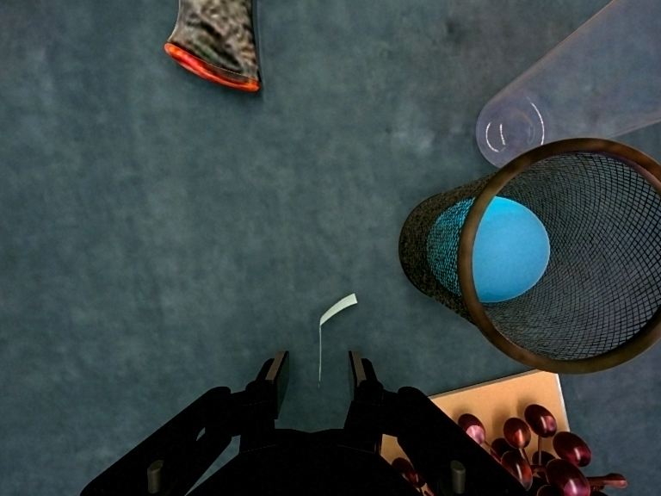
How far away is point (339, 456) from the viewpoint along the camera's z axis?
0.08 metres

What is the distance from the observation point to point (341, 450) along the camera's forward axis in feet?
0.27

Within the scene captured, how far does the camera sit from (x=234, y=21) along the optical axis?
15.6 centimetres

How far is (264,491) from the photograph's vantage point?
0.07 meters

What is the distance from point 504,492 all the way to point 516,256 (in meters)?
0.09

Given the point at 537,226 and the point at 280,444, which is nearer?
the point at 280,444

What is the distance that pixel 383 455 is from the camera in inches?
7.49

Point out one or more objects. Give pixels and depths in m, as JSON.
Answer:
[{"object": "small pale strip", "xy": [349, 298], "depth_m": 0.187}, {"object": "mesh pen cup", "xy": [636, 158], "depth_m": 0.091}]

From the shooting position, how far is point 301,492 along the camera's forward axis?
7.9 centimetres

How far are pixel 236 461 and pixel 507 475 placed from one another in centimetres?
8.9

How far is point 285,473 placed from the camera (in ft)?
0.28

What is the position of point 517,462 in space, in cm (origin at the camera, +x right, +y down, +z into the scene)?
(11.3, 13.0, 15.7)

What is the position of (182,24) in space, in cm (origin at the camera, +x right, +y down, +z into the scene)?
(-9.1, -13.8, 16.0)

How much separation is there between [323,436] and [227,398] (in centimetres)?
5.1

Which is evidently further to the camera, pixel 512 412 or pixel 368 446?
pixel 512 412

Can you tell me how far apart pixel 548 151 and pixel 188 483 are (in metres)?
0.18

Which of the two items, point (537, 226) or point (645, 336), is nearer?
point (645, 336)

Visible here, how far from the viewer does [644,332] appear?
97 millimetres
